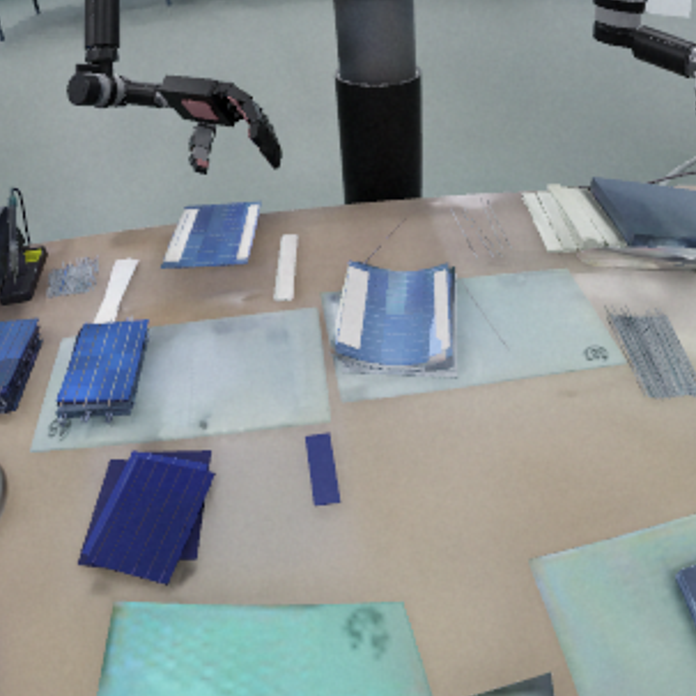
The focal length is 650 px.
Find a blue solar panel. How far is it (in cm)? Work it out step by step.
Pixel: (205, 233)
Endpoints: (170, 237), (254, 232)
Apparent span = √((254 − 170)² + (237 − 232)²) = 84 px
True span ≈ 15.9 cm
Distance = focal length × true span ÷ apparent span = 650 × 15.9 ÷ 84 = 123.0 cm
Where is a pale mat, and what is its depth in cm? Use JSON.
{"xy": [550, 313], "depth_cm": 91.3}
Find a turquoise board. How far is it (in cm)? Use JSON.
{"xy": [191, 692], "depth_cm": 56.8}
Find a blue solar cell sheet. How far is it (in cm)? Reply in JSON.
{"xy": [120, 348], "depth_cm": 90.9}
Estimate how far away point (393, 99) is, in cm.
112.2
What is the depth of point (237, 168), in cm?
300.1
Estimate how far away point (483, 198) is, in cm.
117.3
